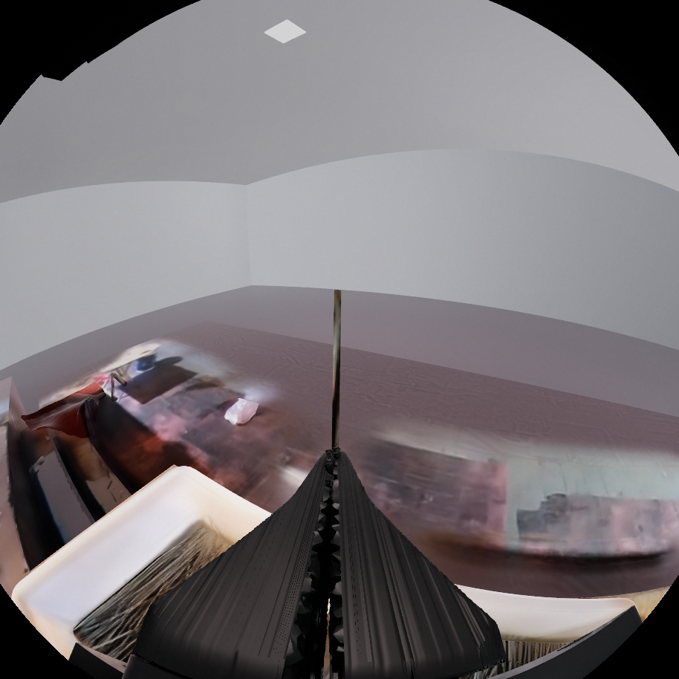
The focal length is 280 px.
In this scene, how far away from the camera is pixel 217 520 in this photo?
1.138ft

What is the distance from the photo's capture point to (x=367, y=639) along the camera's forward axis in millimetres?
19

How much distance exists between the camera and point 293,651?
1.6 centimetres

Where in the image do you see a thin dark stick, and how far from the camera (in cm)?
[335, 416], 9.5 cm

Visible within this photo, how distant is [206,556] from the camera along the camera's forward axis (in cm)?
30.9

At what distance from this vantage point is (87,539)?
198mm

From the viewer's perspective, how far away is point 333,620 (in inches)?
0.91

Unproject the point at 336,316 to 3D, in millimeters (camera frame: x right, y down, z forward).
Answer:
(-1, -8, 98)

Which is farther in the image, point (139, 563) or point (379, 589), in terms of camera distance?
point (139, 563)

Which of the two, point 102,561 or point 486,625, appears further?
point 102,561

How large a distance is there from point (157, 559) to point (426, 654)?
512 millimetres

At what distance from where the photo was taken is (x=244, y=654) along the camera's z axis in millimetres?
15

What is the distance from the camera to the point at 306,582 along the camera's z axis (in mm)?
29

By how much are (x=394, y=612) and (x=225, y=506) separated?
15.58 inches

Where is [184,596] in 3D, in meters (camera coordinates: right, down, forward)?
(-0.021, 0.034, 0.022)

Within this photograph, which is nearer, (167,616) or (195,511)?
(167,616)

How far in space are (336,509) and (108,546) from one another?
1.483 feet

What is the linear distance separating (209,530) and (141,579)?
0.16 m
